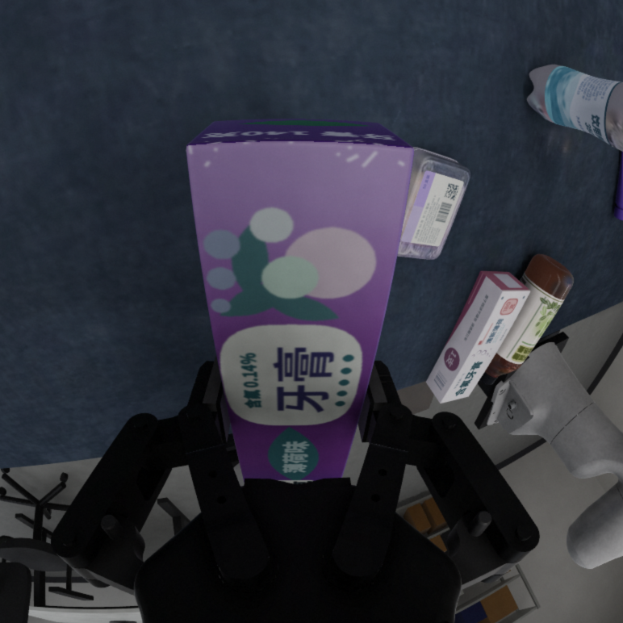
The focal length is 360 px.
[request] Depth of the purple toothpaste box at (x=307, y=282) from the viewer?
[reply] I'd estimate 99 millimetres.
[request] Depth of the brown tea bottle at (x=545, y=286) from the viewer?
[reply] I'd estimate 377 millimetres.
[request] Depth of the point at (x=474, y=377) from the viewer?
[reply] I'd estimate 458 millimetres.
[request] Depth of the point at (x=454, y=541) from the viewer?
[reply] I'd estimate 86 millimetres.
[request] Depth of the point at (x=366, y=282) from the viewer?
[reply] I'd estimate 99 millimetres.
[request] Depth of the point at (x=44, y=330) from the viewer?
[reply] I'd estimate 263 millimetres.
